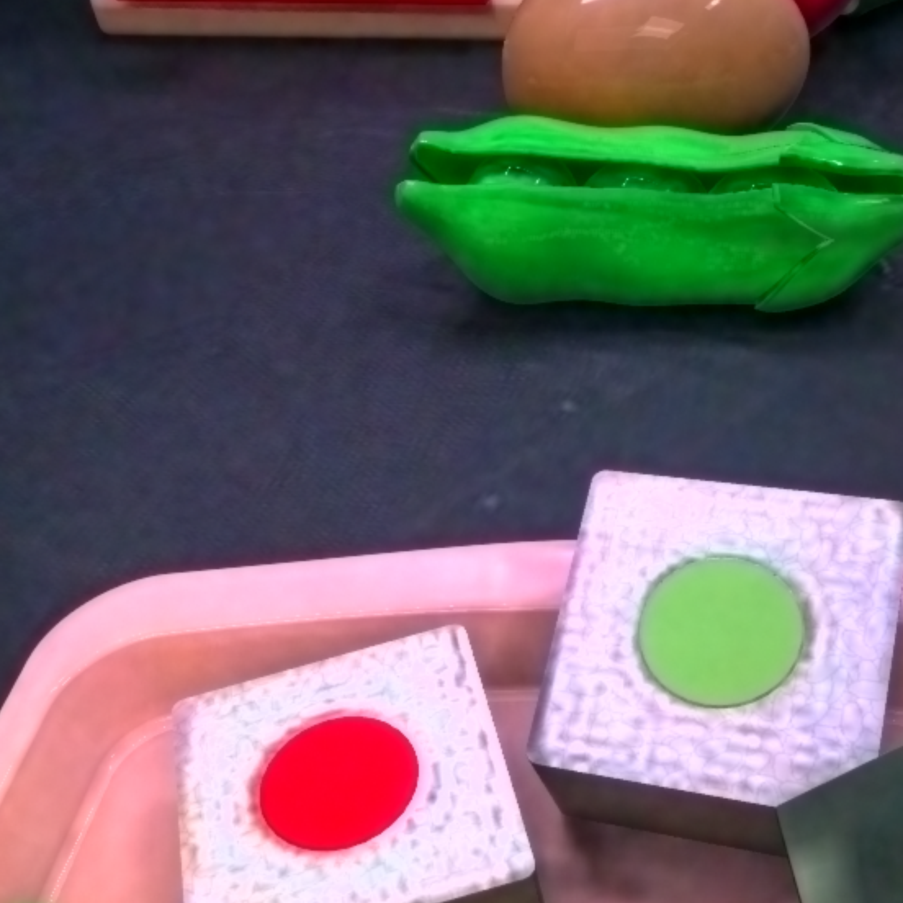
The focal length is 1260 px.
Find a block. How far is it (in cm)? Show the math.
Position in the image: (308, 877)
Opposite edges: (183, 891), (515, 795)
Apparent size = √((515 - 183)² + (891 - 795)²) = 346 px
Physical size ≈ 3.7 cm
Distance = focal length · physical size / apparent size = 1260 · 3.7 / 346 = 13.5 cm
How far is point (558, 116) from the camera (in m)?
0.24
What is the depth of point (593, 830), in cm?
15.6
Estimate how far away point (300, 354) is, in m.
0.24
